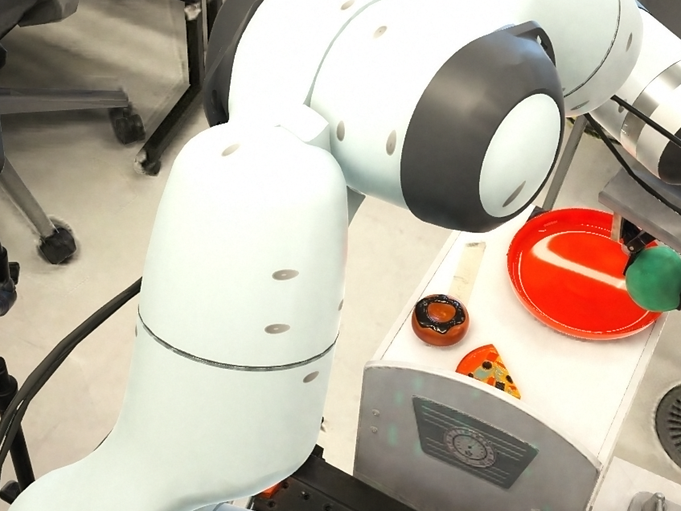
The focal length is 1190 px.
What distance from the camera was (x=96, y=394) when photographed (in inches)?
85.38

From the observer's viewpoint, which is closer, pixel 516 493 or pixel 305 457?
pixel 305 457

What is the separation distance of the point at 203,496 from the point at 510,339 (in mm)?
650

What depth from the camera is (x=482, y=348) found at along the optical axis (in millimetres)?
1216

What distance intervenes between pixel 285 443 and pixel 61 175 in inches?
78.08

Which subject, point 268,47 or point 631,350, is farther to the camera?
point 631,350

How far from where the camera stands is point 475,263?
1.316 meters

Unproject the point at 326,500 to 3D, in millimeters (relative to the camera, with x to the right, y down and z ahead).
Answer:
(-15, 250, 1220)

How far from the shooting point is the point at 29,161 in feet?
8.389

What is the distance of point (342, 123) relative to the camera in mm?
618

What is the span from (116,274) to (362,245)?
1.611 feet

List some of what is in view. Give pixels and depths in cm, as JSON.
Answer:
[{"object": "green egg shaped toy", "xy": [663, 265], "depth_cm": 117.2}, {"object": "brown donut toy", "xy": [439, 315], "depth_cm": 123.6}]

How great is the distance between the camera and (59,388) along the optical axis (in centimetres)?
217.3

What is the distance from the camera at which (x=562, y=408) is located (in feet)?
3.906

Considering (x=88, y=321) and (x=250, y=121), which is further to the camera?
(x=88, y=321)

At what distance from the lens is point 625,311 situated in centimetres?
127.6

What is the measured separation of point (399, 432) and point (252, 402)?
0.648 meters

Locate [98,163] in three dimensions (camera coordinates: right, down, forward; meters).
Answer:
(-0.512, -0.195, 2.562)
